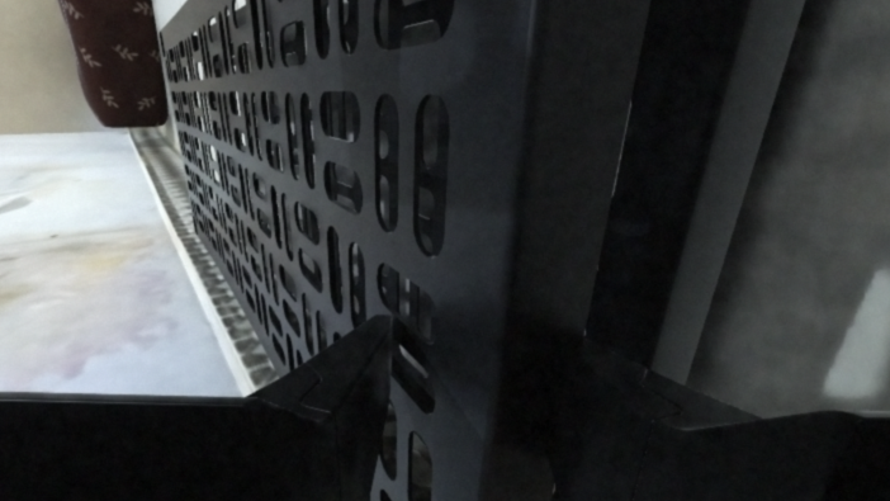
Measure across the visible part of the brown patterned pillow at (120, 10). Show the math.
Physical span ≈ 20.5 cm
Opposite edges: (64, 20), (152, 5)
Span in pixels = √((152 − 64)² + (20 − 5)²) = 89 px
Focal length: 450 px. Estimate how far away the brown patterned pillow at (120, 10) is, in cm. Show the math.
Depth = focal length × physical span ÷ span in pixels = 450 × 20.5 ÷ 89 = 103.7 cm
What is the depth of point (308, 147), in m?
0.282
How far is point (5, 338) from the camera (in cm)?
36.1
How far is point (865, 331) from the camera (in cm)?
10.0
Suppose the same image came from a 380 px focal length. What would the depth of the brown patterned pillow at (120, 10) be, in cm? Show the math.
Depth = focal length × physical span ÷ span in pixels = 380 × 20.5 ÷ 89 = 87.5 cm
